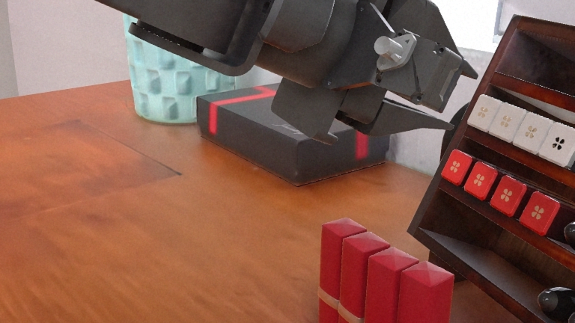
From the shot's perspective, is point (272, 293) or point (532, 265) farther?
point (272, 293)

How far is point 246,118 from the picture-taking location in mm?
709

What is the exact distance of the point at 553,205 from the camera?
1.153 ft

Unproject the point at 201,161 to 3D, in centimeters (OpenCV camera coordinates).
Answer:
(-9.5, 0.0, 73.1)

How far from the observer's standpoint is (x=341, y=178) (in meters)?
0.69

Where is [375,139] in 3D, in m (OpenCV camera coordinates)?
(0.094, -0.024, 0.706)

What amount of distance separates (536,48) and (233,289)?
10.54 inches

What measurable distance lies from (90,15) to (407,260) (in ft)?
3.60

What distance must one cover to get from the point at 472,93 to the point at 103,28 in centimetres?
84.7

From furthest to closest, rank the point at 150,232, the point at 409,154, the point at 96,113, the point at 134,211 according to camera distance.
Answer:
the point at 96,113 > the point at 409,154 > the point at 134,211 > the point at 150,232

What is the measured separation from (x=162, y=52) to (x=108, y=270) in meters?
0.39

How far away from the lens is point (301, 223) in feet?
1.92

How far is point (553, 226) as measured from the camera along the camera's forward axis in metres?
0.35

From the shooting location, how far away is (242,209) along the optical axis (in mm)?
611

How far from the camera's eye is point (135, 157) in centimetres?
73.9

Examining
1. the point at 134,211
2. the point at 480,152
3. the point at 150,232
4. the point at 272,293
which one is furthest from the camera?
the point at 134,211

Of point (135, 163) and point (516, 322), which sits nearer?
point (516, 322)

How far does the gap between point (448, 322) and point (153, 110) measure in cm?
58.1

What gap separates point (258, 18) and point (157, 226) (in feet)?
1.00

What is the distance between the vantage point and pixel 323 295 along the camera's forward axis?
0.42 meters

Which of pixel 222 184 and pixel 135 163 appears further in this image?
pixel 135 163

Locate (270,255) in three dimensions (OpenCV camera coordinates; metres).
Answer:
(-0.014, 0.076, 0.529)

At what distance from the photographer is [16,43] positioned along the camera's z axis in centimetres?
167.4
